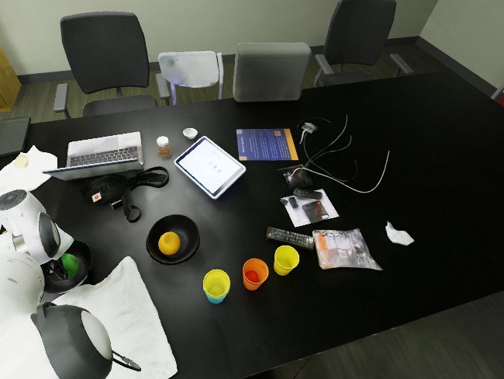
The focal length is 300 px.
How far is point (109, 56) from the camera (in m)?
1.824
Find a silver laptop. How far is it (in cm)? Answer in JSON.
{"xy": [81, 158], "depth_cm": 128.5}
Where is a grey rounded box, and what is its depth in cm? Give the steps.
Pixel: (274, 79)
Edges: (234, 72), (307, 72)
Span in pixels = 307 - 234 = 73 px
Real span ≈ 37.3 cm
Depth = focal length × real span / span in pixels = 300 × 37.3 / 73 = 153.3 cm
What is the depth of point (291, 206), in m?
1.178
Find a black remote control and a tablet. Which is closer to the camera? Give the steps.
Black remote control: pixel (301, 242), depth ≈ 105.6 cm
Tablet: pixel (224, 169), depth ≈ 121.4 cm
Depths: 105.6 < 121.4
Closer: black remote control
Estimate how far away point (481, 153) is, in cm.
143.5
